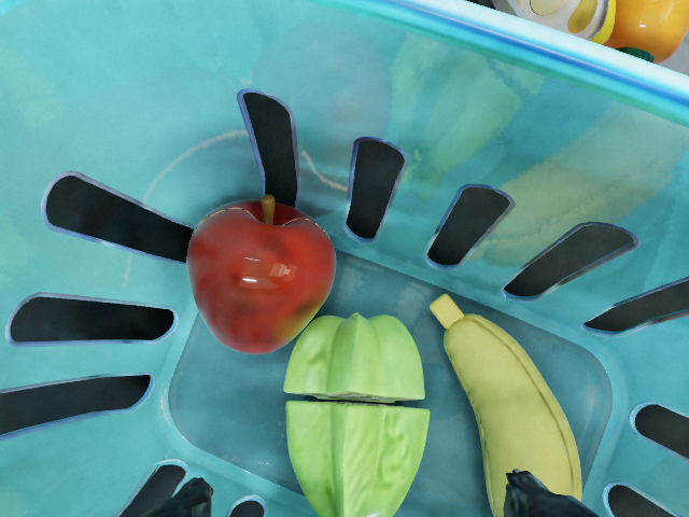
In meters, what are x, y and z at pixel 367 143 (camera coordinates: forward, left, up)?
(0.220, -0.010, 0.049)

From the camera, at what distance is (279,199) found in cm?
22.0

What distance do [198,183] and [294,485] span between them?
0.412 feet

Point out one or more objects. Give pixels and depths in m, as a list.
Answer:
- toy banana (517, 400): 0.180 m
- toy star fruit (325, 347): 0.186 m

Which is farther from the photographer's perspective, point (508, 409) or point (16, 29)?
point (508, 409)

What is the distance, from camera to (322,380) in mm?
181

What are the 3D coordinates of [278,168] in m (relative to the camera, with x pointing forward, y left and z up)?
(0.221, 0.028, 0.038)

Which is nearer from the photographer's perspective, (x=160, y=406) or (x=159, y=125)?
(x=159, y=125)

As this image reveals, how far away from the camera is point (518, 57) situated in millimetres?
88

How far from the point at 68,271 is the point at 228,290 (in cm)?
4.6

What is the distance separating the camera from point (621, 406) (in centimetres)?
20.4

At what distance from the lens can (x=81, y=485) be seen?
0.558 ft

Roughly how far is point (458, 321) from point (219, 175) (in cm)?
10.3

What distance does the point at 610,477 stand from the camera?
199mm

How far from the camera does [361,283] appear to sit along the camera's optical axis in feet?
0.700

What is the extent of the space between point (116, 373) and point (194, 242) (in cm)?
5.9

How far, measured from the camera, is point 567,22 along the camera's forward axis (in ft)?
0.606

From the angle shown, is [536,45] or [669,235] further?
[669,235]
